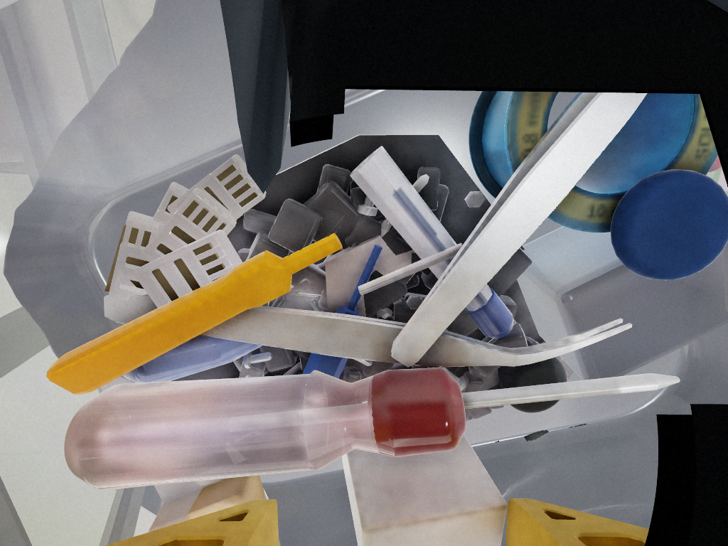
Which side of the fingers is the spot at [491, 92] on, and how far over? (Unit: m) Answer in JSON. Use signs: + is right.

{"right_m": 0.02}

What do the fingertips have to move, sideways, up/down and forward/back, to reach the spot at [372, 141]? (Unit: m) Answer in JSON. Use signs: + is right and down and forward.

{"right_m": 0.00, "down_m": -0.09, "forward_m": 0.01}

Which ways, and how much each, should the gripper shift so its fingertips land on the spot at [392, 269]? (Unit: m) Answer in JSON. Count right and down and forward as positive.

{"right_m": 0.00, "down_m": -0.06, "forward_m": 0.01}

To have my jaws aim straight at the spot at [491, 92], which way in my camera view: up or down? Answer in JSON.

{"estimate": "up"}

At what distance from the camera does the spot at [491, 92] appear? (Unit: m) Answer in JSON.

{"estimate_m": 0.09}

